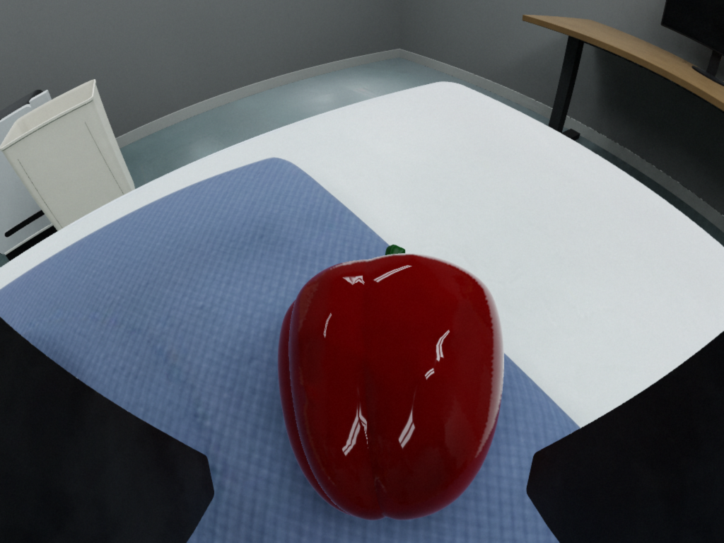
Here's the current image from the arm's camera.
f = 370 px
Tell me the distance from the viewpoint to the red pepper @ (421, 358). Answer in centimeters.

10cm

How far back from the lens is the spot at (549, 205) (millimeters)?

322mm

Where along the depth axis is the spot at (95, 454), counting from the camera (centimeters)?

4cm

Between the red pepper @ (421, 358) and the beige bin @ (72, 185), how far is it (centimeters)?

129cm

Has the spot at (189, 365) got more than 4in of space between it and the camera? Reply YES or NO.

YES

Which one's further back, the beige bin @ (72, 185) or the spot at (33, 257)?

the beige bin @ (72, 185)

